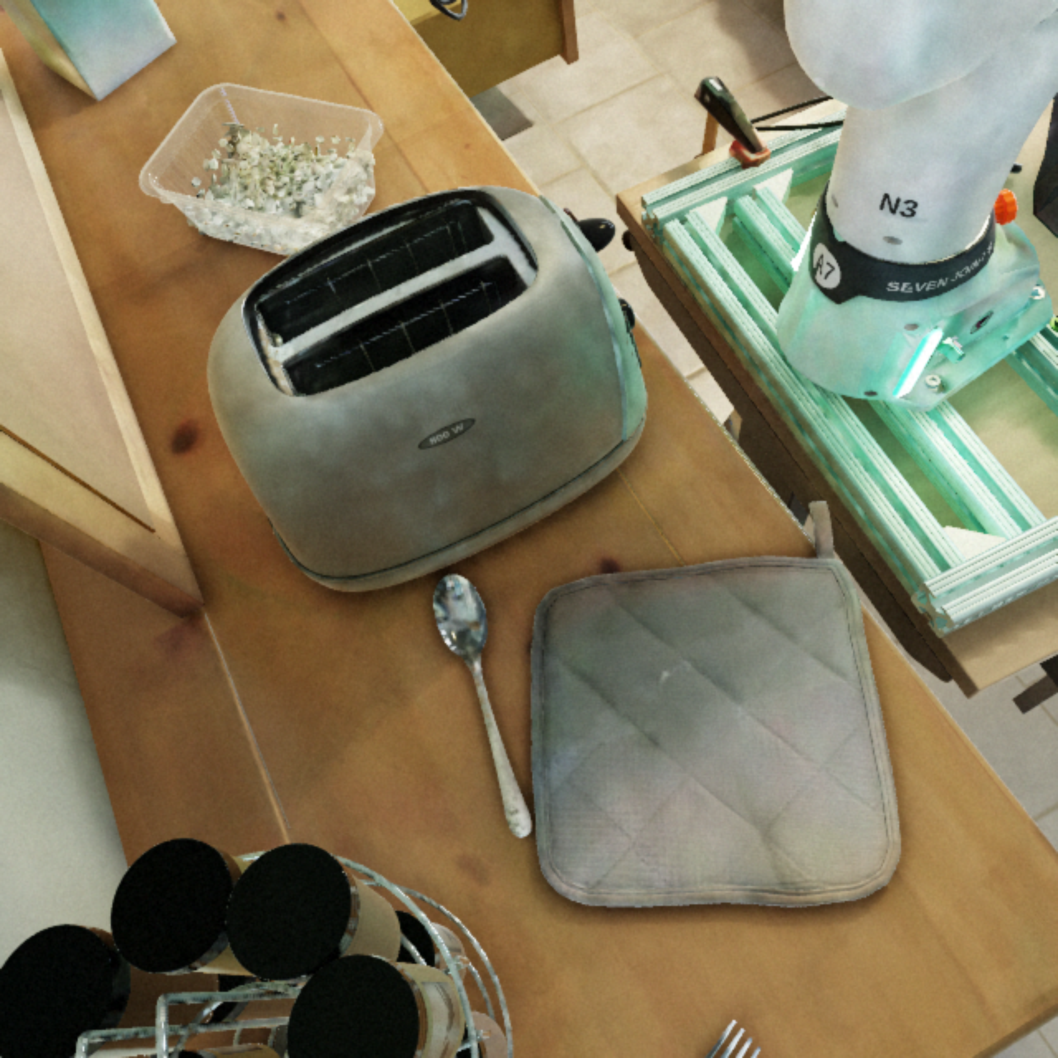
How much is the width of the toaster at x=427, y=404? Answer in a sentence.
Measured across, the toaster at x=427, y=404 comes to 9.5 inches.
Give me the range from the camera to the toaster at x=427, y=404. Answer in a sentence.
The camera sees the toaster at x=427, y=404 at a depth of 18.6 inches.
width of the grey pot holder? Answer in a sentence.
The grey pot holder has a width of 8.4 inches.
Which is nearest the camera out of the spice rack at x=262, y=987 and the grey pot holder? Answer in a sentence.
From the camera's viewpoint, the closer of the spice rack at x=262, y=987 and the grey pot holder is the spice rack.
